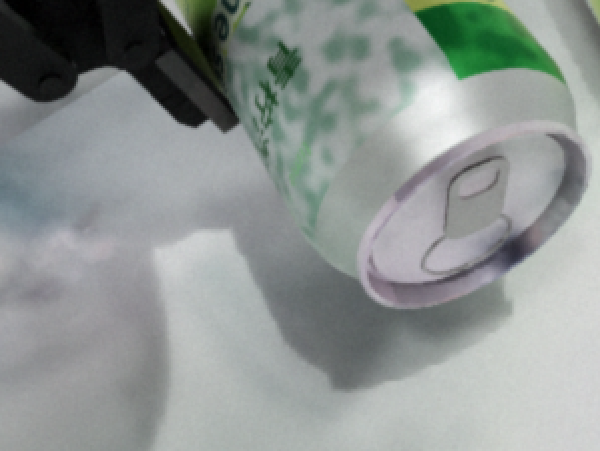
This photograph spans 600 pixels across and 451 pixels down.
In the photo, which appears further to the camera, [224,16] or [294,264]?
[294,264]

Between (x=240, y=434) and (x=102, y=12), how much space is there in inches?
4.70

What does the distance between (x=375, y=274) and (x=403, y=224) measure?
0.062ft

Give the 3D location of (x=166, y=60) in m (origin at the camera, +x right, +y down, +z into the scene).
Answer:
(-0.030, -0.037, 0.230)

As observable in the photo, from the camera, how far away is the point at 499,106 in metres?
0.19

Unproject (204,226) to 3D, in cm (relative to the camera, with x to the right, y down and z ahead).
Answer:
(-2.9, 0.0, 31.4)

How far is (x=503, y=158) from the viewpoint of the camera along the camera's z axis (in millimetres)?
200

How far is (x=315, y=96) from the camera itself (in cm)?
20.4

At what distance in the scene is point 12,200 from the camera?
325 millimetres

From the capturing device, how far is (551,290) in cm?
29.2

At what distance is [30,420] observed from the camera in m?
0.28

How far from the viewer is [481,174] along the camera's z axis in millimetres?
204

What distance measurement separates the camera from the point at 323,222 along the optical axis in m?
0.21

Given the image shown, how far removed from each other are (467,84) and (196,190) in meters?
0.14

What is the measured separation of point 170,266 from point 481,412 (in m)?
0.10

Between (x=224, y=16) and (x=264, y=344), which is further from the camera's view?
(x=264, y=344)
